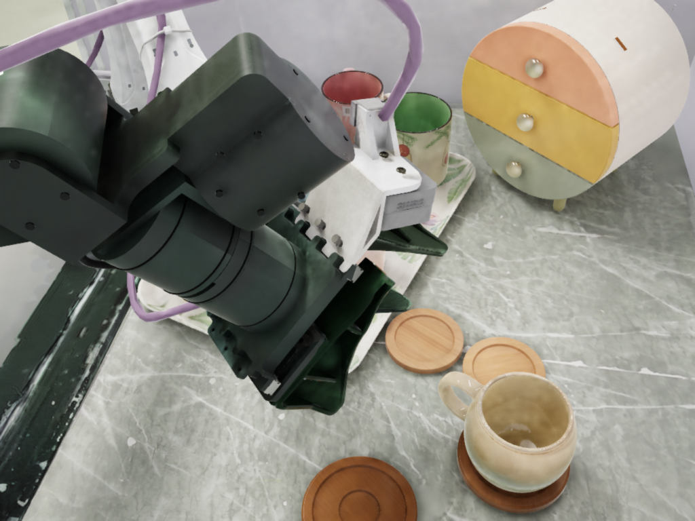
object width the light brown coaster at pixel (423, 330) ... 90 mm
the tan cup at pixel (533, 456) - width ... 104 mm
closer one (the tan cup at pixel (533, 456), the round drawer box) ... The tan cup
